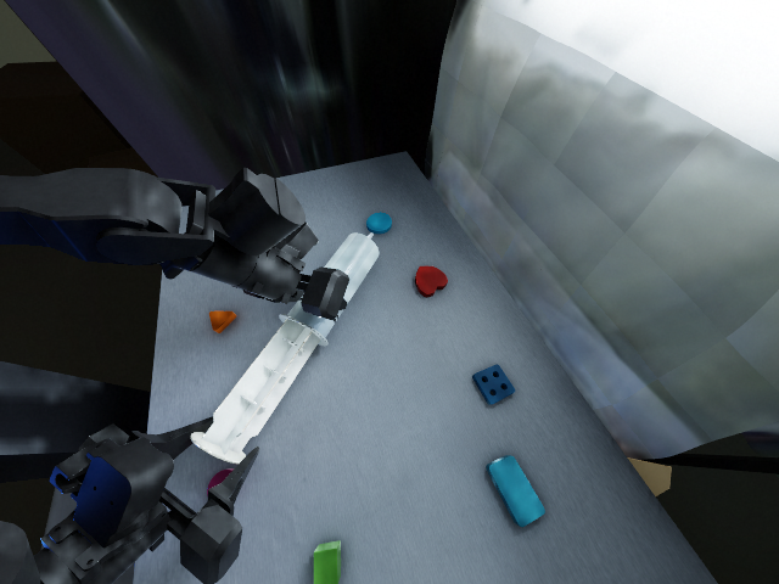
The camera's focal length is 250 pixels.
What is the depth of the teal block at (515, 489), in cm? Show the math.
Real size ≈ 4.1 cm
Endpoints: (501, 497), (529, 482)
Apparent size = √((529 - 501)² + (497 - 482)²) = 32 px
Distance = focal length × real size / apparent size = 250 × 4.1 / 32 = 32.0 cm
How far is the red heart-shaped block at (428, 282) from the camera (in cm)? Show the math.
Real size ≈ 6.0 cm
Endpoints: (415, 282), (447, 282)
Apparent size = 447 - 415 = 32 px
Distance = focal length × real size / apparent size = 250 × 6.0 / 32 = 46.9 cm
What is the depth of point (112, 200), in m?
0.191
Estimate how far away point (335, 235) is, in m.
0.543
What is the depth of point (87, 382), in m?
0.530
